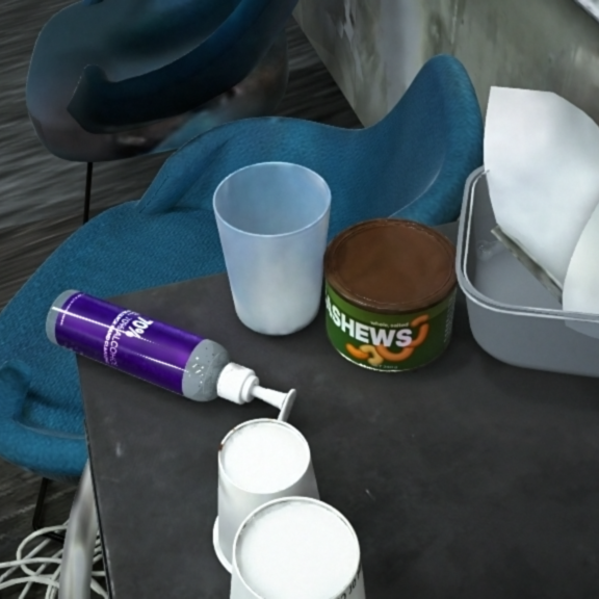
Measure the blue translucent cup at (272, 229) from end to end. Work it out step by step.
Actual span ≈ 14.0 cm
Endpoints: (272, 162), (272, 335)
Span in pixels = 335 - 162 = 173 px
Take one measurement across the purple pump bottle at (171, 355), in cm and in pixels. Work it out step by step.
Actual span ≈ 4.7 cm
Endpoints: (159, 386), (182, 329)
Span in pixels = √((182 - 159)² + (386 - 329)²) = 61 px
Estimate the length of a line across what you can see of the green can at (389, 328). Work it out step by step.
Actual span ≈ 10.0 cm
Endpoints: (325, 324), (452, 332)
Span in pixels = √((452 - 325)² + (332 - 324)²) = 127 px
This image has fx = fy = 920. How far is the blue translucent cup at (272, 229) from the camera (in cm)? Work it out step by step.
Distance from the camera = focal length × actual span / span in pixels = 920 × 14.0 / 173 = 74.5 cm
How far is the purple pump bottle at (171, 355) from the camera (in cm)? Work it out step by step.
Distance from the camera = focal length × actual span / span in pixels = 920 × 4.7 / 61 = 70.9 cm
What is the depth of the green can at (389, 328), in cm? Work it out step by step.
Distance from the camera = focal length × actual span / span in pixels = 920 × 10.0 / 127 = 72.4 cm
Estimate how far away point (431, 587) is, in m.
0.590
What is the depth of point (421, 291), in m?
0.680
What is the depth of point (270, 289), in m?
0.707
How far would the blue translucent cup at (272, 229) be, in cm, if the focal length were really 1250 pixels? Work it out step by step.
Distance from the camera = focal length × actual span / span in pixels = 1250 × 14.0 / 173 = 101.2 cm
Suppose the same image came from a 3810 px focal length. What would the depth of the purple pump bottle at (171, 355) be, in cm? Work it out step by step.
Distance from the camera = focal length × actual span / span in pixels = 3810 × 4.7 / 61 = 293.6 cm
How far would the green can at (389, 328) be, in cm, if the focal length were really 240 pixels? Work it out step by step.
Distance from the camera = focal length × actual span / span in pixels = 240 × 10.0 / 127 = 18.9 cm
